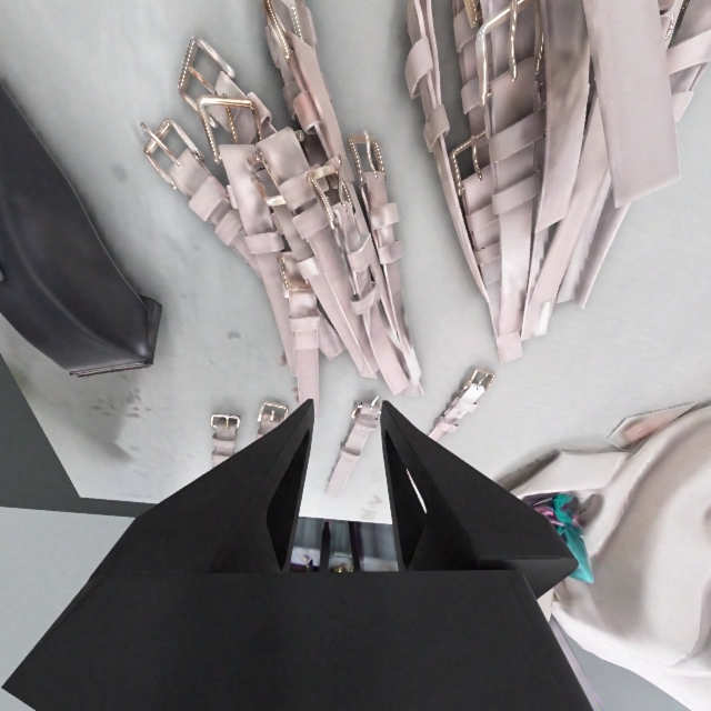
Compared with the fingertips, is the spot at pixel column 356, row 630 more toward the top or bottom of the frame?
The spot at pixel column 356, row 630 is closer to the bottom edge than the fingertips.

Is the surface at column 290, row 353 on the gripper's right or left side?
Confirmed: left.

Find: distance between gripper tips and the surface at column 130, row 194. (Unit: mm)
The gap is 189 mm.

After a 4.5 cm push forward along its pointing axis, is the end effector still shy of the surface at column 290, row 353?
yep

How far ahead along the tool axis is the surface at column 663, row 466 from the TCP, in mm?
About 58 mm along the axis.

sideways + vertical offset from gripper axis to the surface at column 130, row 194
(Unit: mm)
It's 135 mm to the left and 105 mm up.

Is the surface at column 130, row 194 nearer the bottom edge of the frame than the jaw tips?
Nope.

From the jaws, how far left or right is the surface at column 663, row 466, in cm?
Estimate: 35.4 cm to the right.

